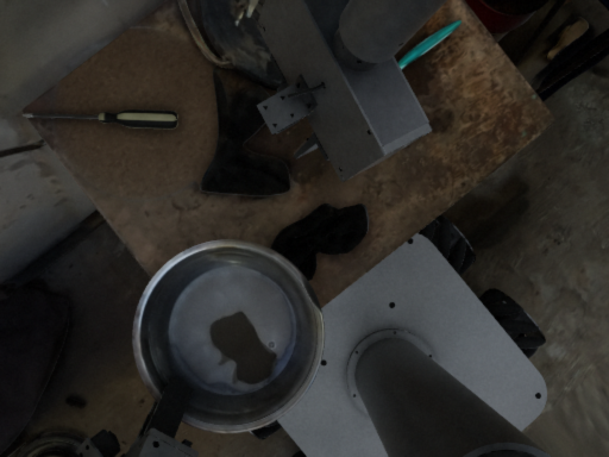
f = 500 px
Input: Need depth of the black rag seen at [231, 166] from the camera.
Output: 22.4in
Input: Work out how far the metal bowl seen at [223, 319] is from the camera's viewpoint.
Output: 20.8in
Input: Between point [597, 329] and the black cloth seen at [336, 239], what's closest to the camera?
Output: the black cloth seen at [336, 239]
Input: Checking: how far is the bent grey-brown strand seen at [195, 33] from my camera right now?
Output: 22.9in
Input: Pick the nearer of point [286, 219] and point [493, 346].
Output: point [286, 219]
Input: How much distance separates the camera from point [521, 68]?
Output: 54.0in
